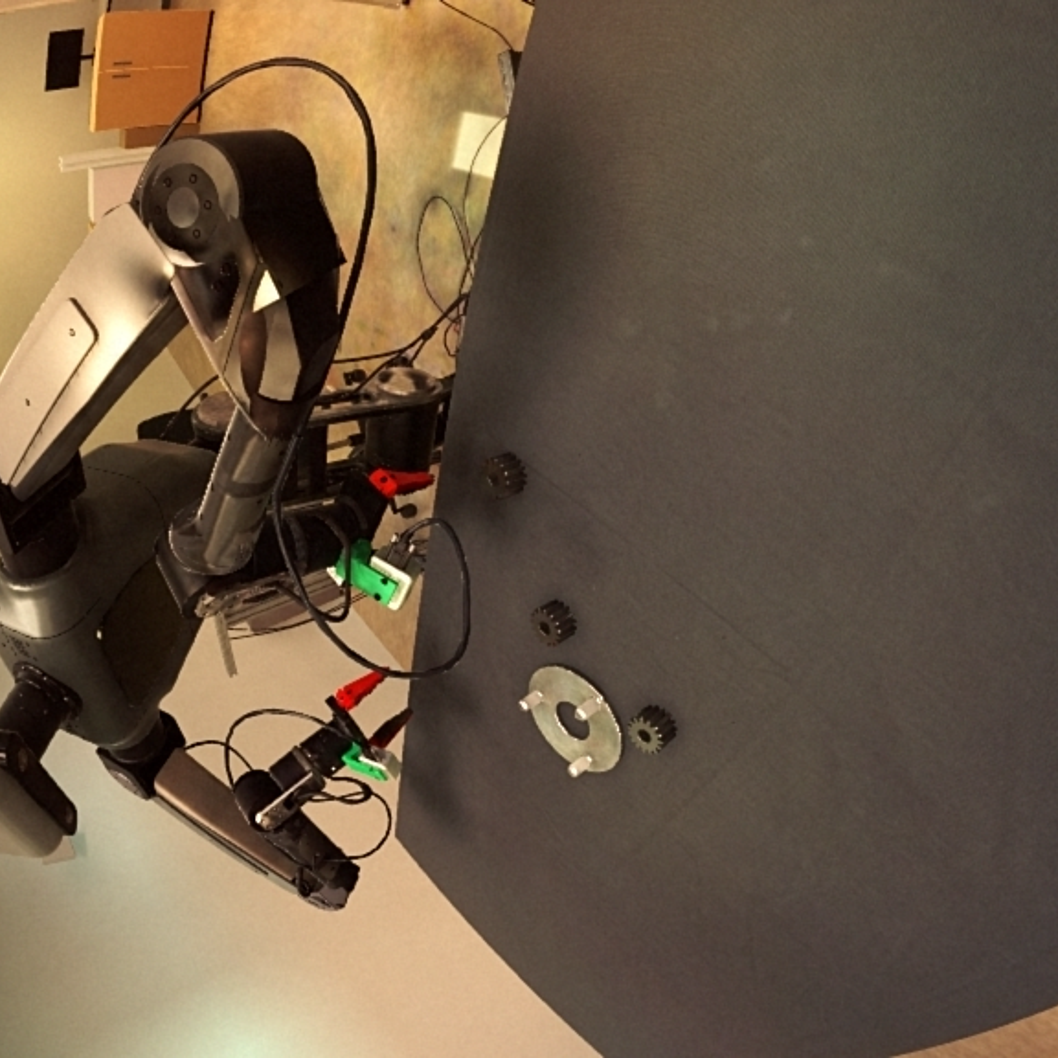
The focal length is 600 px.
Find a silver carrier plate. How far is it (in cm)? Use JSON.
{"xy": [603, 719], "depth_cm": 59.1}
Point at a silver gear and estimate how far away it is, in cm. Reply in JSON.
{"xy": [651, 722], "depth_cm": 51.8}
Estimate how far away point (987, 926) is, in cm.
31.7
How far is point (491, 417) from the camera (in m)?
0.58
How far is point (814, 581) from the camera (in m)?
0.39
